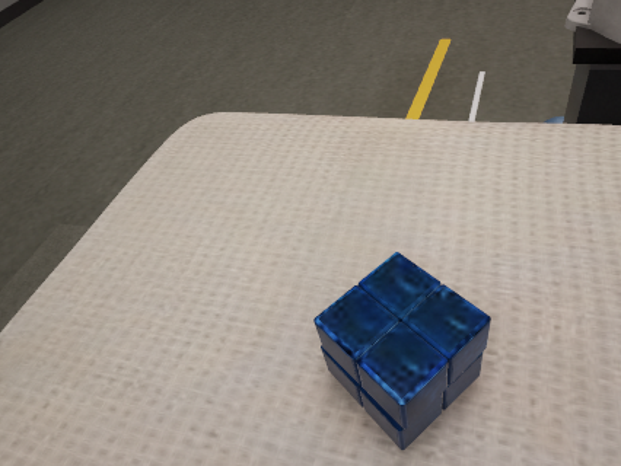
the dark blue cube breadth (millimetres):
77
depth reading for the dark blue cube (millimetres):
207
